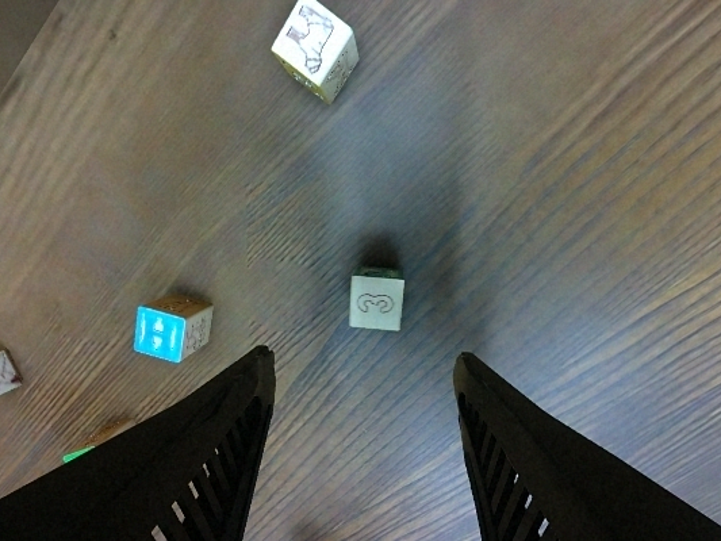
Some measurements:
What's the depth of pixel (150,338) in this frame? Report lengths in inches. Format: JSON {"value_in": 7.5}
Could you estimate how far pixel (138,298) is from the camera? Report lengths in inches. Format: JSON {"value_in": 8.7}
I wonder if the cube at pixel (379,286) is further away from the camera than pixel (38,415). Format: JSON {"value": false}
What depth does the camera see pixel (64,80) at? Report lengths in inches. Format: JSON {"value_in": 7.7}
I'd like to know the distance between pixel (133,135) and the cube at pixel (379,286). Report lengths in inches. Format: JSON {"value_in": 7.2}
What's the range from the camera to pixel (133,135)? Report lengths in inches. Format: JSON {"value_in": 7.8}
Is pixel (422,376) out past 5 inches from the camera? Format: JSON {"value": true}
